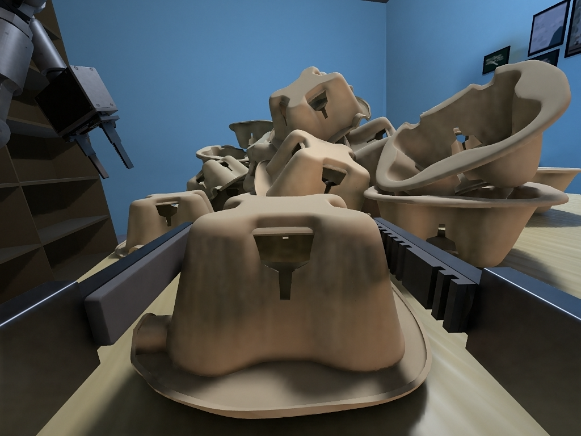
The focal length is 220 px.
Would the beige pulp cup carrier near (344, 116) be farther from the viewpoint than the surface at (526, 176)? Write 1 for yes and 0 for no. 1
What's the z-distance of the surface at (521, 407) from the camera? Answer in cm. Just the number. 6.5
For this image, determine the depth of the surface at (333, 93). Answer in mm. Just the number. 213
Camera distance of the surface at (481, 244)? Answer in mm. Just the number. 130
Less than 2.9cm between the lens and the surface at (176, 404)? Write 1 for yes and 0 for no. 0
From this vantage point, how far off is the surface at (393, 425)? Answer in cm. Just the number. 6.2
